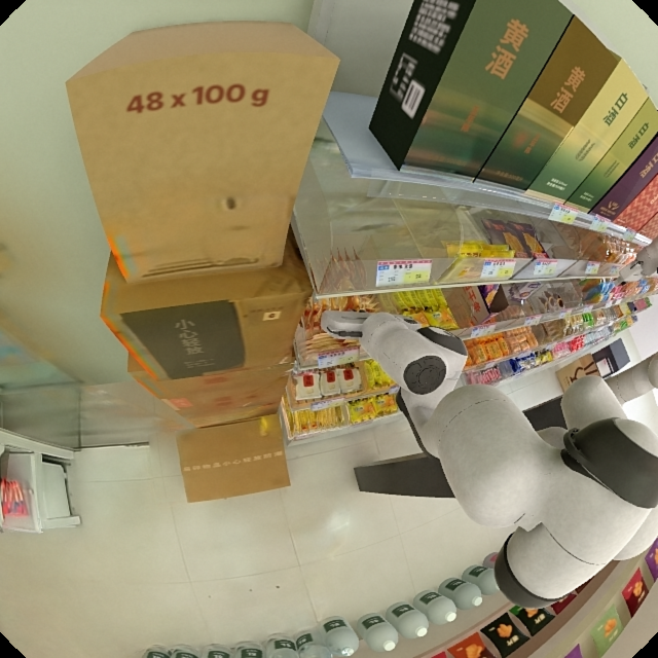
<question>Estimate how far from the lens the purple gift box near [621, 189] is. Tell me briefly.</question>
<answer>Maybe 39.8 centimeters.</answer>
<question>Checking: how far is the carton near [204, 131] from my camera right now? Answer in a sentence.</question>
<answer>I'd estimate 26.9 centimeters.</answer>
<question>depth from camera for the cardboard box near [219, 474]
Answer in a sentence.</question>
<answer>The cardboard box near [219, 474] sits about 116.4 centimeters away.</answer>
<question>Find the real distance, not the image one, between the purple gift box near [621, 189] and the cardboard box near [219, 474]. Tell me briefly.</question>
<answer>Roughly 162.5 centimeters in a straight line.</answer>
<question>How far apart, point to point, are pixel [384, 335] and the carton near [204, 131]? Tell me briefly.</question>
<answer>roughly 41.1 centimeters</answer>
<question>Pixel [209, 34] closer than pixel [586, 137]? Return a boolean.</question>
<answer>True</answer>
<question>I'd like the distance from the camera to the dark green gift box near [439, 133]. Tell me briefly.</question>
<answer>28.1 centimeters, roughly.</answer>
